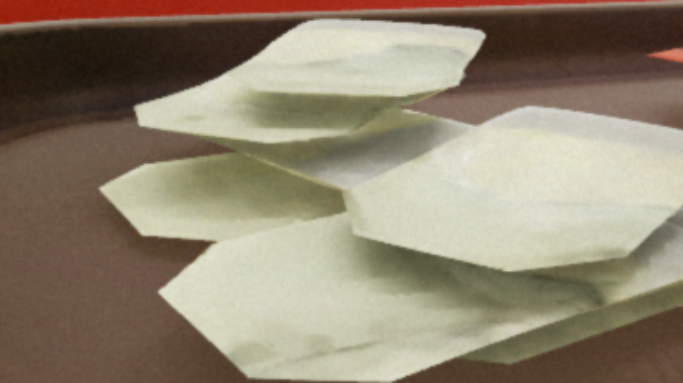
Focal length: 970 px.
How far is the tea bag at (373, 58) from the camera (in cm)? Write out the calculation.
Real span ≈ 3.7 cm
Edges: (251, 58), (472, 58)
Apparent span = 472 - 251 = 221 px
Depth = focal length · real span / apparent span = 970 · 3.7 / 221 = 16.2 cm
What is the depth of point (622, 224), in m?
0.109
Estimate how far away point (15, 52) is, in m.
0.198
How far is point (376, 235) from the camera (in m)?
0.105
